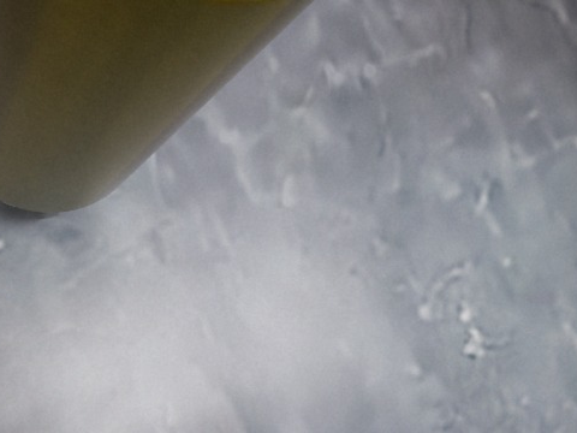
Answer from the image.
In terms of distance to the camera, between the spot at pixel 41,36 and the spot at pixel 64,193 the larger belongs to the spot at pixel 64,193.
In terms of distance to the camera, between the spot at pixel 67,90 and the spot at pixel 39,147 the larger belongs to the spot at pixel 39,147.
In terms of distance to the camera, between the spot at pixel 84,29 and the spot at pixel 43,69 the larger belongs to the spot at pixel 43,69.
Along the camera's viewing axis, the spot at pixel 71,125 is 19.4 cm out.
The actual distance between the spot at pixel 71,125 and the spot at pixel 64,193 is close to 7.1 cm.
